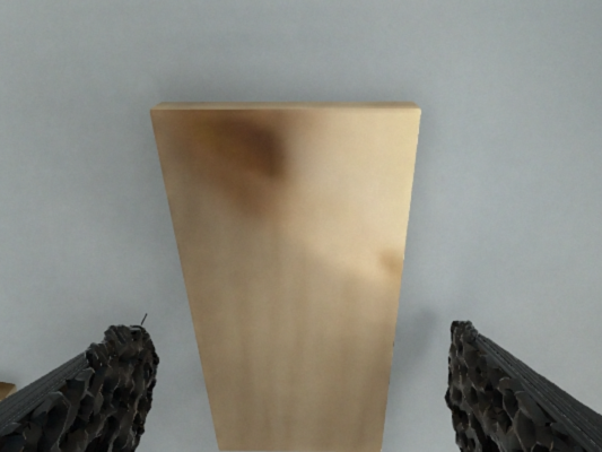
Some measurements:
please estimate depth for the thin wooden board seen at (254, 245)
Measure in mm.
The depth is 84 millimeters.
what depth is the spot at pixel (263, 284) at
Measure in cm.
About 8.9 centimeters.
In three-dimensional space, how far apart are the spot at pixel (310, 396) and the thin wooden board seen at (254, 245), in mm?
It comes to 47 millimeters.
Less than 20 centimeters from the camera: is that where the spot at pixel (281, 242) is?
yes
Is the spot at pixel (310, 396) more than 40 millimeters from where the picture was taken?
yes
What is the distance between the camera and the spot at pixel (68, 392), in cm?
Around 6.6 centimeters.
